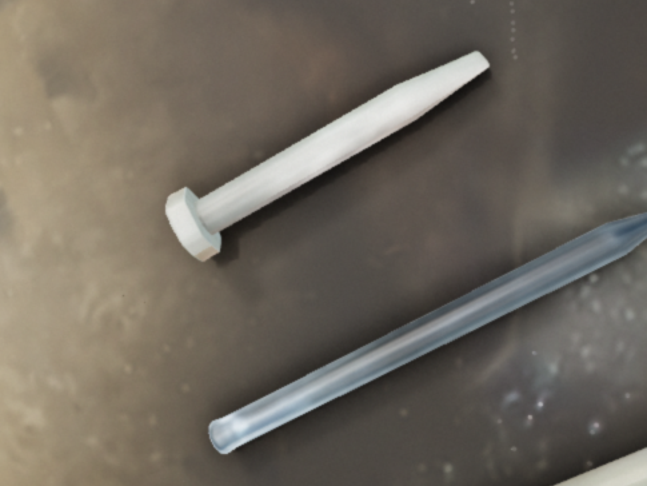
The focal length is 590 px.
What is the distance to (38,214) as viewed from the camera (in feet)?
1.000

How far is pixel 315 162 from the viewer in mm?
259

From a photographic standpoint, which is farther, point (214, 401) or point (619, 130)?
point (214, 401)

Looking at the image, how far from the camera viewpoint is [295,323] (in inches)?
11.01

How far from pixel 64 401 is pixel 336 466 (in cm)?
14.6

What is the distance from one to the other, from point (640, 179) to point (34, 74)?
300 millimetres

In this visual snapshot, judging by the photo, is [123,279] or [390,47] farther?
[123,279]

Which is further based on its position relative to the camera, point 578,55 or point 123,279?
point 123,279

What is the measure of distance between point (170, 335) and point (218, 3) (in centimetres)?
16.8

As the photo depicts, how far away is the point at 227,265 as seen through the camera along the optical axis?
28.6cm

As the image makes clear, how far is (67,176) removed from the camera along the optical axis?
0.302m

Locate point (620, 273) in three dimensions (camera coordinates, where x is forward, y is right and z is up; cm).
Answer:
(25.6, 12.5, -1.3)

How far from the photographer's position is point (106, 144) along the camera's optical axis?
29.8cm

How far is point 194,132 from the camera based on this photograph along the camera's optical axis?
29.0 cm

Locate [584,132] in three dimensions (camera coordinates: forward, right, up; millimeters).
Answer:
(259, 112, 47)

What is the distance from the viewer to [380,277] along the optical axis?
0.273m

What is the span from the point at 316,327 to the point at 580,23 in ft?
0.581
